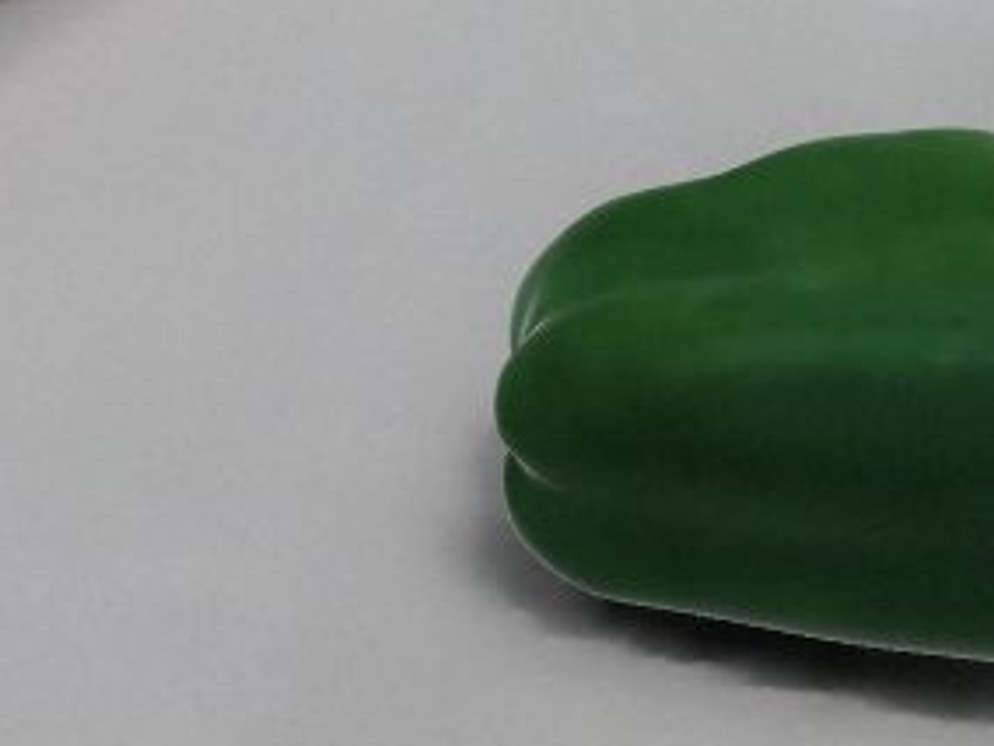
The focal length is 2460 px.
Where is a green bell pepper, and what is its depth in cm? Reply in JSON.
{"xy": [768, 337], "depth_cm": 33.1}
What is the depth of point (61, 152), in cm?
43.5
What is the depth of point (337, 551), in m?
0.373
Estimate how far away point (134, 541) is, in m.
0.368
